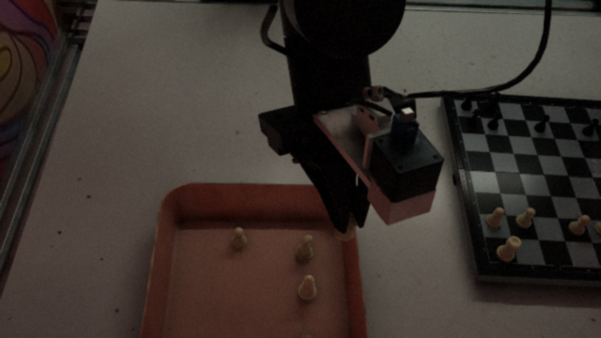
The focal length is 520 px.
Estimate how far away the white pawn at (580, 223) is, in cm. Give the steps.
True span ≈ 2.4 cm
Opposite edges: (571, 233), (588, 216)
Span in the image = √((588 − 571)² + (233 − 216)²) = 24 px
Depth = focal length × true span ÷ span in the image = 520 × 2.4 ÷ 24 = 52.0 cm
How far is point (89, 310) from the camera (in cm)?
46.4
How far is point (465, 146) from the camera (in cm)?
58.3
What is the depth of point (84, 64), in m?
0.657
